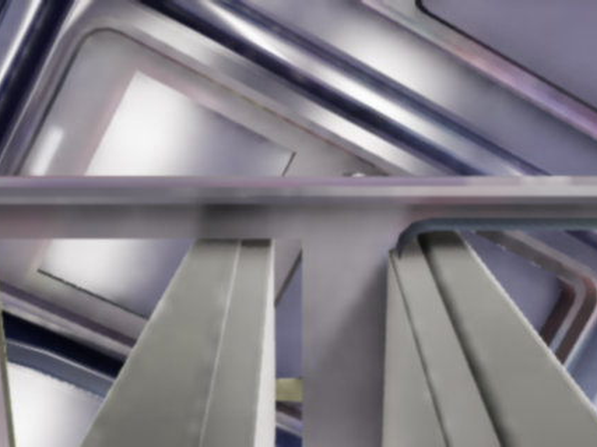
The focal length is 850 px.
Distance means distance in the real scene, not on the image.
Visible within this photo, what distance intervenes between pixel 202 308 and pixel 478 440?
25 millimetres

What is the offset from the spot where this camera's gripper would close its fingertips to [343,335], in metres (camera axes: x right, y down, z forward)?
(0.001, 0.000, -0.006)

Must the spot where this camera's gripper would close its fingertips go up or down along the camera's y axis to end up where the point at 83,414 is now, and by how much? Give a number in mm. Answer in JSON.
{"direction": "down", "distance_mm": 22}

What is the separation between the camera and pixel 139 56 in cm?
13.7

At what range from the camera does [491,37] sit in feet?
0.49

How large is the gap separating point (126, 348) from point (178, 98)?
4.3 cm

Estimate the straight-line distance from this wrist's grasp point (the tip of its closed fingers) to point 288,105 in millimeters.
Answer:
65

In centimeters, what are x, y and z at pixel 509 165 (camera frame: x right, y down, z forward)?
(3.7, -1.0, 14.9)

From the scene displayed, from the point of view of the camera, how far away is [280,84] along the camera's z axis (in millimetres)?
144

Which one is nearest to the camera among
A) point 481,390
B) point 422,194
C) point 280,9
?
point 481,390

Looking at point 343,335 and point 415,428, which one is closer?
point 415,428

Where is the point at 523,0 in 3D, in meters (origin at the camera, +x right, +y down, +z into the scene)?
(0.039, -0.039, 0.148)

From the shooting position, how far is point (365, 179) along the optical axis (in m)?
0.08

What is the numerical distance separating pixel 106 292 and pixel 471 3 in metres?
0.08

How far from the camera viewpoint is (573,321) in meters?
0.16

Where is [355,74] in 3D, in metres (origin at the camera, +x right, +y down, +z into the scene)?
(0.010, -0.025, 0.142)

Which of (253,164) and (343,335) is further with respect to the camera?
(253,164)

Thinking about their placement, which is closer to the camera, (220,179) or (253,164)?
(220,179)

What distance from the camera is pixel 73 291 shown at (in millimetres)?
142

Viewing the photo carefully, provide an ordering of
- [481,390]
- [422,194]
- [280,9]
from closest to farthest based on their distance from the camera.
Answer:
[481,390]
[422,194]
[280,9]

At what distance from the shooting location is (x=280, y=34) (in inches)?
5.44

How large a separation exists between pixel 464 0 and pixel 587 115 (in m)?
0.03

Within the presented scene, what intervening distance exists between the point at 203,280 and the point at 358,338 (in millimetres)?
19

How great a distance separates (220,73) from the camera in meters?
0.14

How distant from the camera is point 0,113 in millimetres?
132

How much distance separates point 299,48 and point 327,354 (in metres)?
0.07

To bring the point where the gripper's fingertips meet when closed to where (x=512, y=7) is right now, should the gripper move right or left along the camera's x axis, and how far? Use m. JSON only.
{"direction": "right", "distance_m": 0.034}
